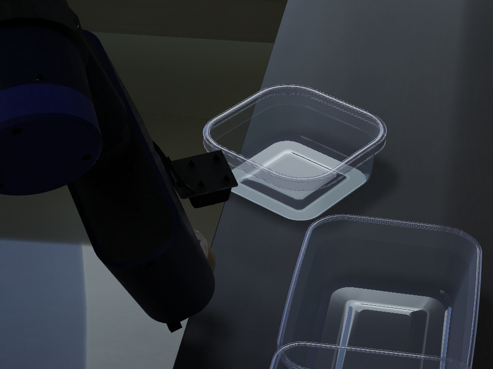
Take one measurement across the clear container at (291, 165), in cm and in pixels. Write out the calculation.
True size ≈ 12.9 cm
Edge pixels: (217, 115), (366, 182)
Size in pixels = √((366 - 217)² + (182 - 115)²) = 163 px
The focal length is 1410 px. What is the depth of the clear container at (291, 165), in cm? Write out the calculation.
Distance from the camera = focal length · true size / size in pixels = 1410 · 12.9 / 163 = 111.6 cm
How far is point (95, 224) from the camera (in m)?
0.744
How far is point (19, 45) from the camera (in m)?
0.592
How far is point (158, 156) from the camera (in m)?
0.829
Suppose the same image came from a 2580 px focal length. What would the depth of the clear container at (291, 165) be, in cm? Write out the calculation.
Distance from the camera = focal length · true size / size in pixels = 2580 · 12.9 / 163 = 204.2 cm
